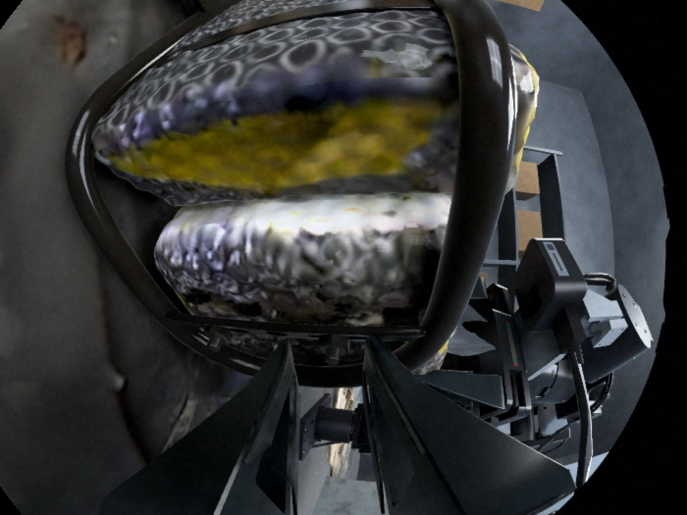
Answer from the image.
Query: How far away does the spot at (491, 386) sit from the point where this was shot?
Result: 12.8 cm
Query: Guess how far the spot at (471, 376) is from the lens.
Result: 13.4 cm
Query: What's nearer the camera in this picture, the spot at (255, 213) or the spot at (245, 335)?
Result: the spot at (255, 213)
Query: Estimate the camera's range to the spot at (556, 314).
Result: 11.4 cm
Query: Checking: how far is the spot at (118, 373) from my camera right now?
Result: 8.4 cm
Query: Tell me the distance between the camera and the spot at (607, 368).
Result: 12.6 cm
